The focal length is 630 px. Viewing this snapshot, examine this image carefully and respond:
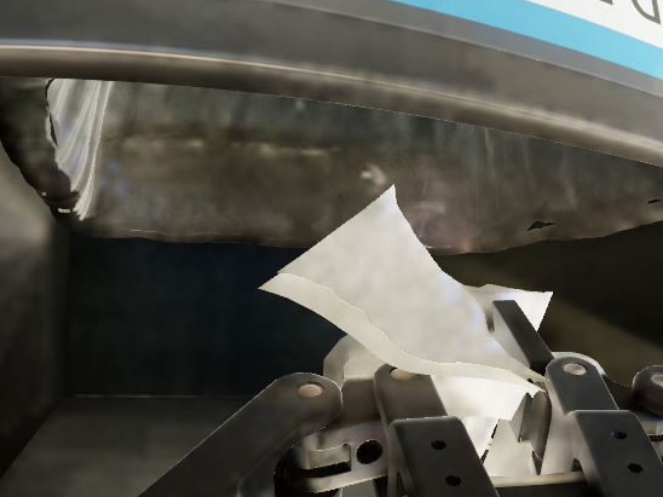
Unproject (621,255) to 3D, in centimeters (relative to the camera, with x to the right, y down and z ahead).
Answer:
(22.1, 0.2, 45.1)

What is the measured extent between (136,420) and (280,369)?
0.818 ft

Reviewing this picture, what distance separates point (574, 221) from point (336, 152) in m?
0.23

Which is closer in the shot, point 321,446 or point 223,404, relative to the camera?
point 321,446

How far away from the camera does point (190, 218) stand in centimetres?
54.1

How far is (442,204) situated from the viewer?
609 millimetres

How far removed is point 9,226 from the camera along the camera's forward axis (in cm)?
31.6

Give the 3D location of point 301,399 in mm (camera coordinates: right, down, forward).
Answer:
(-6, 28, 114)

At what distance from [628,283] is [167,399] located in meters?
0.51

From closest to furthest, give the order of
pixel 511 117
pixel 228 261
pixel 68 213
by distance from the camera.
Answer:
1. pixel 511 117
2. pixel 68 213
3. pixel 228 261

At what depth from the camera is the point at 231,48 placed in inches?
5.58

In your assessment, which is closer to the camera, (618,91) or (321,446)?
(321,446)

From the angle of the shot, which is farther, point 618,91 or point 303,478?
point 618,91

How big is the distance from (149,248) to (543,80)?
0.62 m

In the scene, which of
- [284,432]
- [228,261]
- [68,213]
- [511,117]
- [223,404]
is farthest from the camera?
[228,261]

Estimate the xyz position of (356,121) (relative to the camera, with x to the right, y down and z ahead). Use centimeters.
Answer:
(2.3, -12.0, 59.2)

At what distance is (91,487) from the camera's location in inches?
11.61

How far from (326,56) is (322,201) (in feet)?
1.41

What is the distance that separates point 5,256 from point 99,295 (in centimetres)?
40.1

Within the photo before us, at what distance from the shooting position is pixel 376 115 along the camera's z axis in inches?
23.61

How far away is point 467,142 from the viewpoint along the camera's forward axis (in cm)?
59.1

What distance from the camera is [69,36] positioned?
13.0 cm

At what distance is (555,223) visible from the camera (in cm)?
48.2
